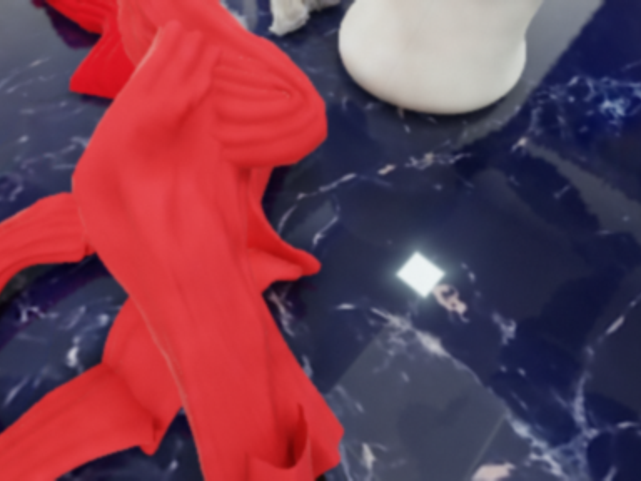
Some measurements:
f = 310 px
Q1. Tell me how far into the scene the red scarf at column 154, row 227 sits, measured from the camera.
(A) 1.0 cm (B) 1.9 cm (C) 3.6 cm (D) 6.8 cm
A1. D

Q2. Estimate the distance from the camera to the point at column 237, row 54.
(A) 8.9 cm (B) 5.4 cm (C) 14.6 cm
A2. A

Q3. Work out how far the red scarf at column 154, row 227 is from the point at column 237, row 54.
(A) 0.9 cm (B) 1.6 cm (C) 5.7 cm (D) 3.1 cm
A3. C

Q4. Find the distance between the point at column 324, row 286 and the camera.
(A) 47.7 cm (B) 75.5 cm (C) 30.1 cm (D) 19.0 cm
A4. D

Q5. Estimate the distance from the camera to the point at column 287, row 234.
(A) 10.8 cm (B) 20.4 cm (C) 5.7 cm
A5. B

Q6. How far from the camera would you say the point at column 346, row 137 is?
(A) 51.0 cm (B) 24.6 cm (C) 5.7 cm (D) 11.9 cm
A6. B

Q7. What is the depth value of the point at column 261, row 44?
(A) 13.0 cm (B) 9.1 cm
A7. B

